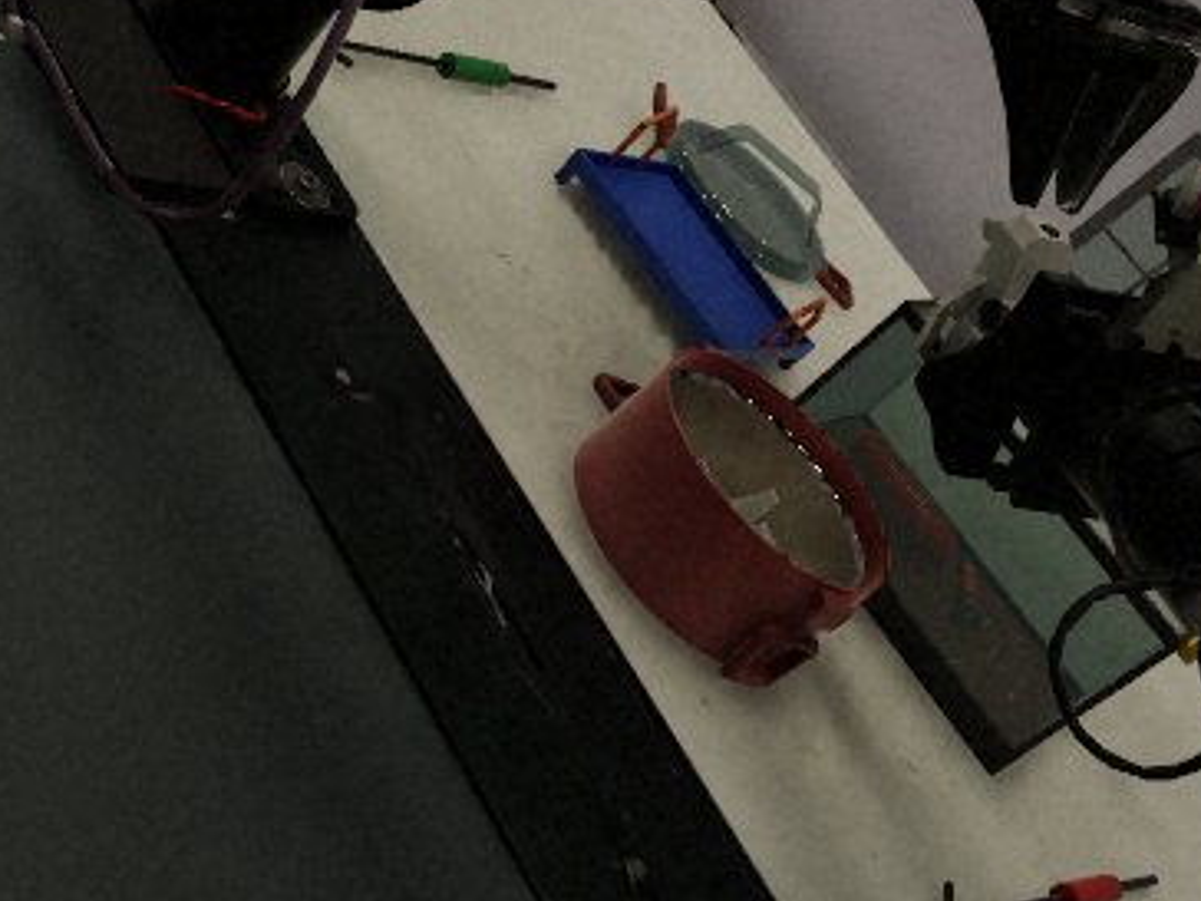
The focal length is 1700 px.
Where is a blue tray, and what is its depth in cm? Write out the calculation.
Position in the image: (641, 199)
Endpoints: (617, 145), (804, 359)
Size in the image = √((804 − 617)² + (359 − 145)²) = 284 px
Actual size ≈ 17.6 cm
Depth = focal length × actual size ÷ size in the image = 1700 × 17.6 ÷ 284 = 105.4 cm
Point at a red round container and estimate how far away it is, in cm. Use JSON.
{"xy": [724, 414], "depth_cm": 86.2}
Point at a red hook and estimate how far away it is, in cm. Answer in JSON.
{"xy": [1100, 889], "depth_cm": 86.7}
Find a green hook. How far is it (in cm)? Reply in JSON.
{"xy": [456, 67], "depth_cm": 100.4}
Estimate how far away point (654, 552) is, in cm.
76.0
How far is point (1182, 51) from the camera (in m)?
0.769
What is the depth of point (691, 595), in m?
0.760
